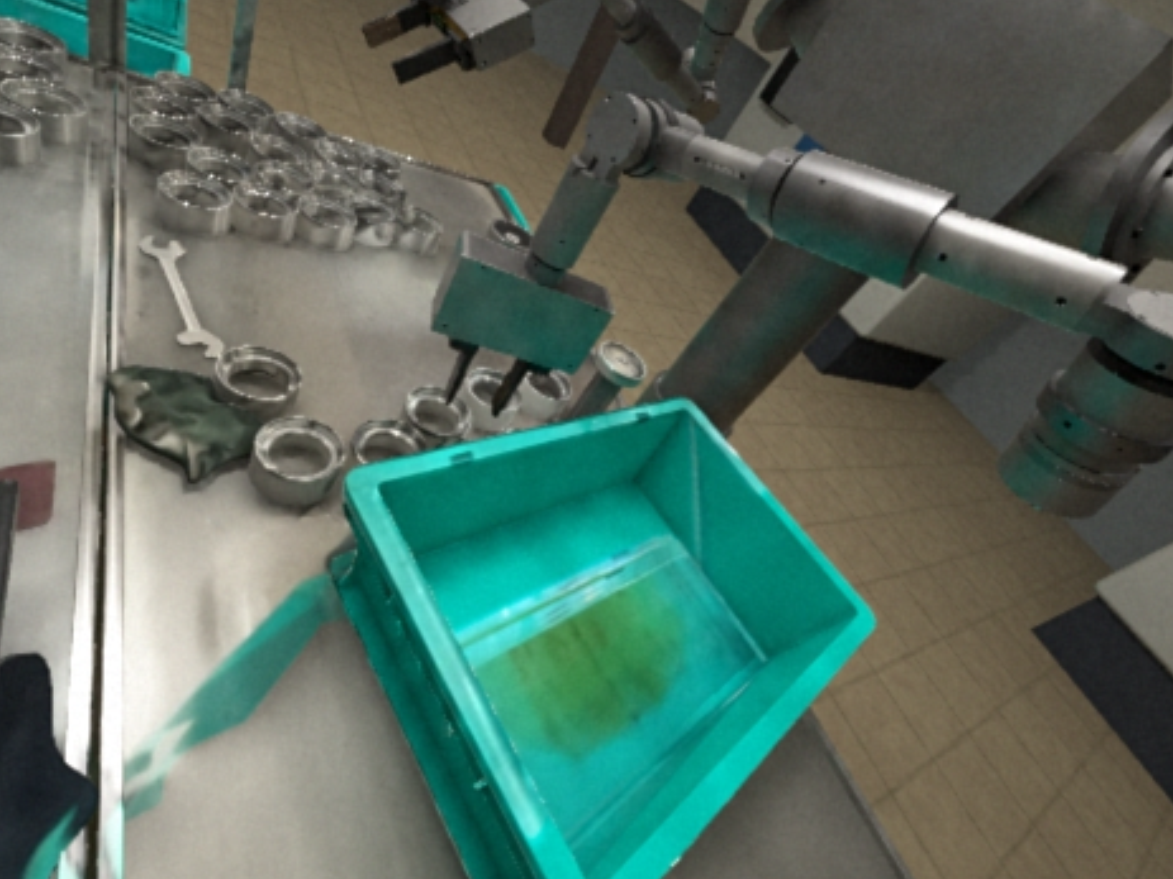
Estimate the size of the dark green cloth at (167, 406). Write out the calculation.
Physical size ≈ 12.5 cm
Endpoints: (116, 369), (238, 458)
Size in pixels = √((238 − 116)² + (458 − 369)²) = 151 px
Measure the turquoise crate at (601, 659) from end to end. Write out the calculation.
Physical size ≈ 32.1 cm
Endpoints: (524, 429), (706, 824)
Size in pixels = √((706 − 524)² + (824 − 429)²) = 435 px
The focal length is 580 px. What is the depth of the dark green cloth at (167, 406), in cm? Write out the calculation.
Depth = focal length × physical size / size in pixels = 580 × 12.5 / 151 = 48.0 cm
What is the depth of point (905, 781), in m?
1.798
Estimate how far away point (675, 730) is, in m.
0.542
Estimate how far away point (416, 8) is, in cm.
72.8
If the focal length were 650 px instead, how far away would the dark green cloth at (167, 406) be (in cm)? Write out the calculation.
Depth = focal length × physical size / size in pixels = 650 × 12.5 / 151 = 53.8 cm
